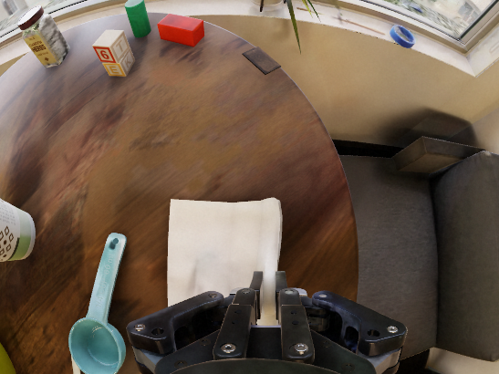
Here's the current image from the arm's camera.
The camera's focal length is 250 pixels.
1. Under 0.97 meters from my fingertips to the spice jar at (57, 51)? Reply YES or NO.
YES
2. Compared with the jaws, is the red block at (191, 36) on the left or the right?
left
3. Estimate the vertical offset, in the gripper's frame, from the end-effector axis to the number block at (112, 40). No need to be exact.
0.25 meters up
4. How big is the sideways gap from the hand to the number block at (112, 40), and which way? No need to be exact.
0.18 meters left
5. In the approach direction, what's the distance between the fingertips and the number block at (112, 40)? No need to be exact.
0.04 meters
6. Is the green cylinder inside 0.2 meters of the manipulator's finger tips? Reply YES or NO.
NO
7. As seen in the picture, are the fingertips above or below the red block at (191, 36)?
below
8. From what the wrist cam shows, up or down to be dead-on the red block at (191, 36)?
up
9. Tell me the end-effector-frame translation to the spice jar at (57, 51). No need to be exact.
0.33 meters left / 0.29 meters up / 0.07 meters forward
